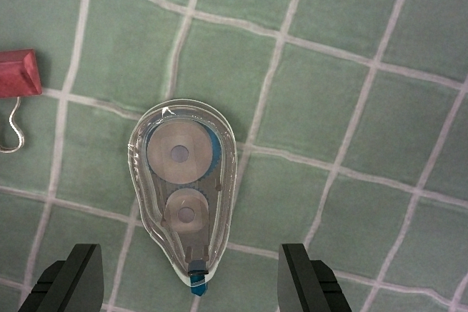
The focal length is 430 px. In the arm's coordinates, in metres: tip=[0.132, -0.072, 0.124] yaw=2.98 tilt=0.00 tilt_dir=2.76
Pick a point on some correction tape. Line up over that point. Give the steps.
Correction tape: at (166, 184)
Going straight down, the gripper lands at: (193, 212)
Offset right in the image: about -0.011 m
Offset up in the image: about 0.012 m
Image right, in the arm's axes = (cos(yaw), sin(yaw)) = (cos(2.98), sin(2.98)) = (-0.987, 0.161)
Image up, in the arm's axes = (-sin(yaw), cos(yaw)) = (-0.161, -0.987)
Move = offset right * image right + offset up * image up = -0.011 * (-0.987, 0.161) + 0.012 * (-0.161, -0.987) = (0.009, -0.014) m
Goal = tip + move = (0.132, -0.072) + (0.009, -0.014) = (0.141, -0.086) m
Distance to move = sqrt(0.009^2 + (-0.014)^2) = 0.017 m
Lined up to begin with (within 0.02 m)? 0.017 < 0.02, so yes
